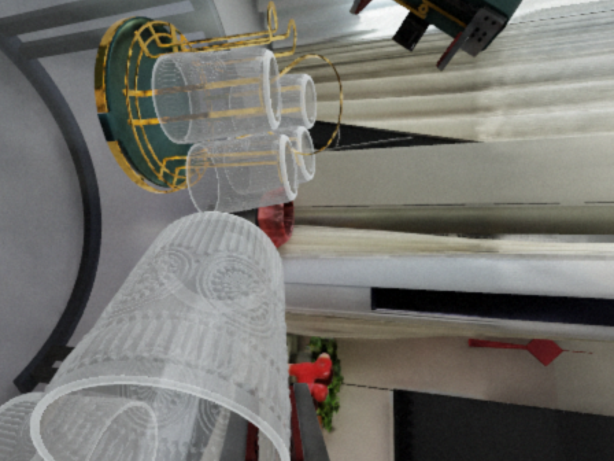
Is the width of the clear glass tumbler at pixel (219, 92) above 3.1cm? yep
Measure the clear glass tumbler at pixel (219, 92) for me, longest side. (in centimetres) Looks like 11.4cm.
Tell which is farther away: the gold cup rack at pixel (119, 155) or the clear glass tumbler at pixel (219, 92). Farther: the gold cup rack
